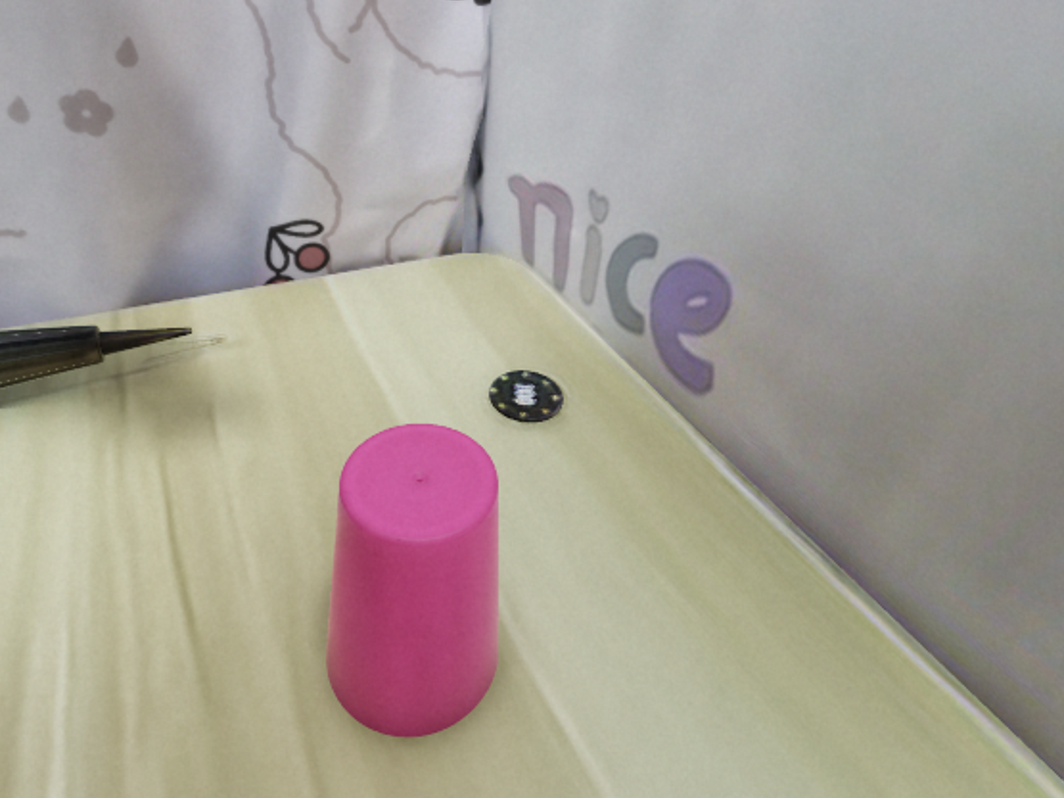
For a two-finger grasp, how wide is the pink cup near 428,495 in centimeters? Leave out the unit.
4.8
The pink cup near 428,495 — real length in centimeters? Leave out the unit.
9.6
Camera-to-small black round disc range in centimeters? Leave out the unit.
33.5
